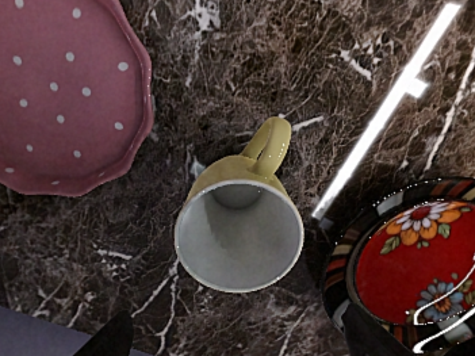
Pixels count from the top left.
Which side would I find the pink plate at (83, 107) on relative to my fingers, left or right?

Left

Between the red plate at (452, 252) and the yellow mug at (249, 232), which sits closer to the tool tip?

The yellow mug

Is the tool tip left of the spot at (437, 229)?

Yep

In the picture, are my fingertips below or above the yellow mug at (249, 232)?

Below

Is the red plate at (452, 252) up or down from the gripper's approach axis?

Down

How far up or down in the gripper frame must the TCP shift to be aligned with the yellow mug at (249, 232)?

Down 45 mm

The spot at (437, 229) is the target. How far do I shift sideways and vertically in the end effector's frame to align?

Right 213 mm; down 64 mm

